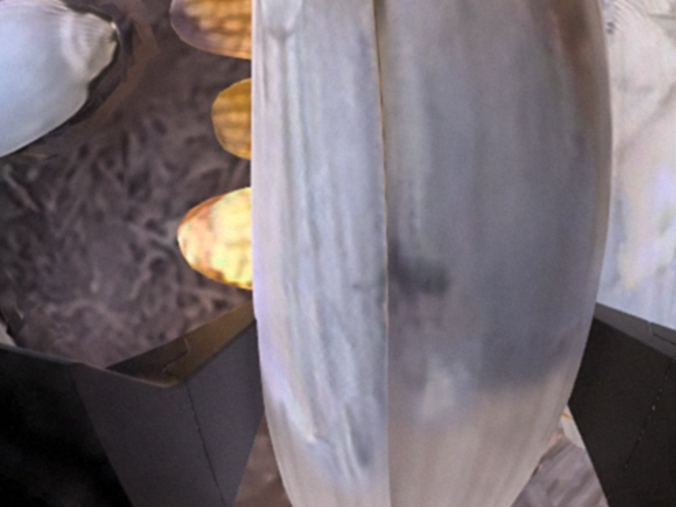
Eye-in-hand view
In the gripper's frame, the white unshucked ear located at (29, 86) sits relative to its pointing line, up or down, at 64 millimetres up.
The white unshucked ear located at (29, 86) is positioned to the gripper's left.
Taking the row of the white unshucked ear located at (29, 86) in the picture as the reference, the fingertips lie below it.
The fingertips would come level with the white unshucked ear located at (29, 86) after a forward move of 13 millimetres.
